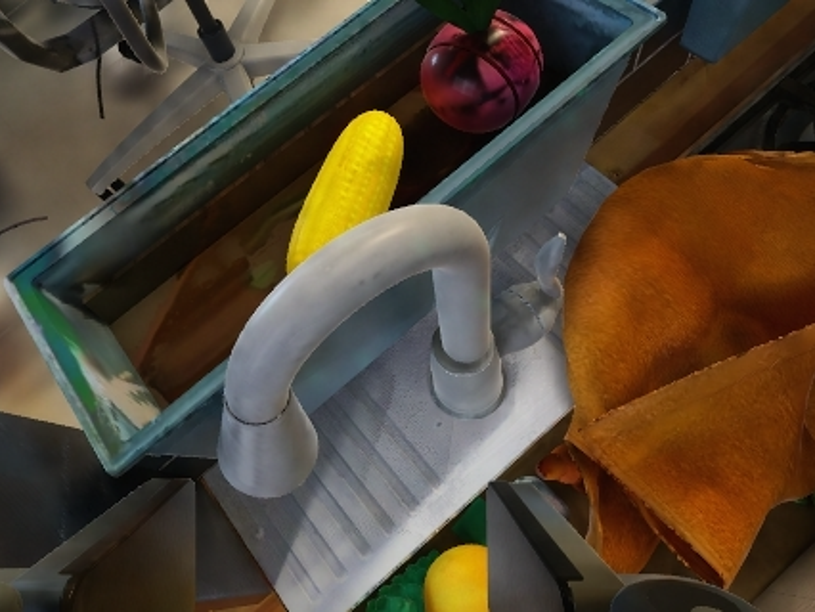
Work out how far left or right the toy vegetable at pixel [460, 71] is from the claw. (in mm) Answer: 41 mm to the right
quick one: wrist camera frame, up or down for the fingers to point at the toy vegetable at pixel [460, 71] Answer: up
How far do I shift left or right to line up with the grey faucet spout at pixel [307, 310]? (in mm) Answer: 11 mm to the left
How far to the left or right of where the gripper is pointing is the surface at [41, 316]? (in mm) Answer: 122 mm to the left
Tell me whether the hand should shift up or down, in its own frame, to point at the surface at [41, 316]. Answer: up
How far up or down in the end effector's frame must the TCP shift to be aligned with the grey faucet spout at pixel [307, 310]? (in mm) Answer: 38 mm up
